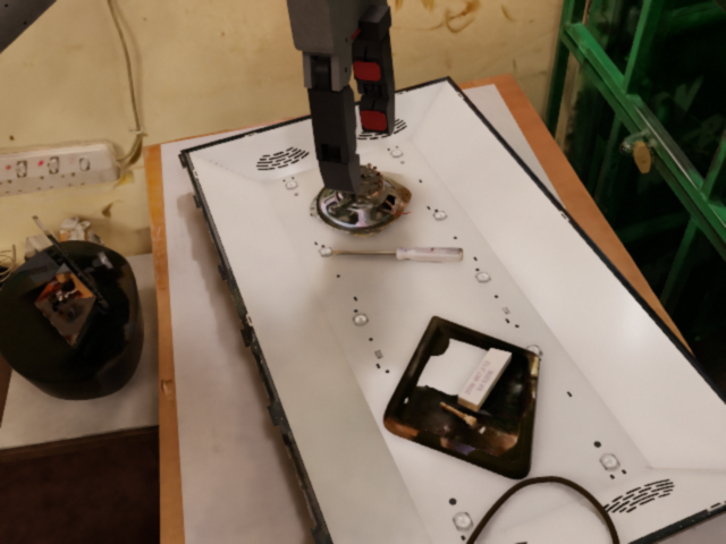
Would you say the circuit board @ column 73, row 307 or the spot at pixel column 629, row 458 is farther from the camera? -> the circuit board @ column 73, row 307
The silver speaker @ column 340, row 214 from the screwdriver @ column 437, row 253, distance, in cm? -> 14.9 cm
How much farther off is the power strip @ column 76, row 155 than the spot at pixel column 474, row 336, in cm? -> 46.0 cm
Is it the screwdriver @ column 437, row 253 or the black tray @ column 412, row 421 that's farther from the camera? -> the screwdriver
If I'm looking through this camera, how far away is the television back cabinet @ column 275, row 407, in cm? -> 75.4 cm
